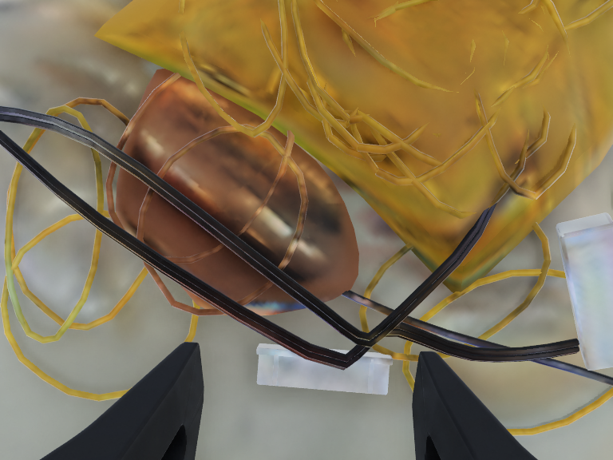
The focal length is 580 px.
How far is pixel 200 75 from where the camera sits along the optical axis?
0.120 m

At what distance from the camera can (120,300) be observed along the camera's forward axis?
12.6cm

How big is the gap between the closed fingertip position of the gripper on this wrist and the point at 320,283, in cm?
1.8

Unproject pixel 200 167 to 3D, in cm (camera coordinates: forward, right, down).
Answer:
(12.1, -2.2, -1.3)

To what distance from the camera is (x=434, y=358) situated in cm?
10.2

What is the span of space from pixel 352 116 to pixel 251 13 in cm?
2.7

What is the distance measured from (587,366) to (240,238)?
7.4 cm

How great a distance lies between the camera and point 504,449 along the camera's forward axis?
7.4cm

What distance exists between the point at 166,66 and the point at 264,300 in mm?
53

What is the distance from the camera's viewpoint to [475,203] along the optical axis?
0.113 meters

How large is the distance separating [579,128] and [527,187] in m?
0.015

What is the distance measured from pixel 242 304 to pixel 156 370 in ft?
0.090

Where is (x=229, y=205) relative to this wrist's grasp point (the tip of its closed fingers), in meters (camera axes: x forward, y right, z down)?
(0.009, -0.016, -0.032)

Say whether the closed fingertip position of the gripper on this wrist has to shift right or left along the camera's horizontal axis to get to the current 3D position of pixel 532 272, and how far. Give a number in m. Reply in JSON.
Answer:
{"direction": "right", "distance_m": 0.048}

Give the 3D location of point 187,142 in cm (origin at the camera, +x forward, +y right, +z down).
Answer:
(12.1, -2.5, -1.8)

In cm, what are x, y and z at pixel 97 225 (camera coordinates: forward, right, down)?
(11.5, -4.1, -0.1)

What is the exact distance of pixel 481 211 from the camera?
0.113m

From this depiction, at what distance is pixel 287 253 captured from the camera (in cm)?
11.9

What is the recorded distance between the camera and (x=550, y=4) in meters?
0.111

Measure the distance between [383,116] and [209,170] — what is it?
38mm

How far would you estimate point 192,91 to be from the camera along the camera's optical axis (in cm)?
12.3
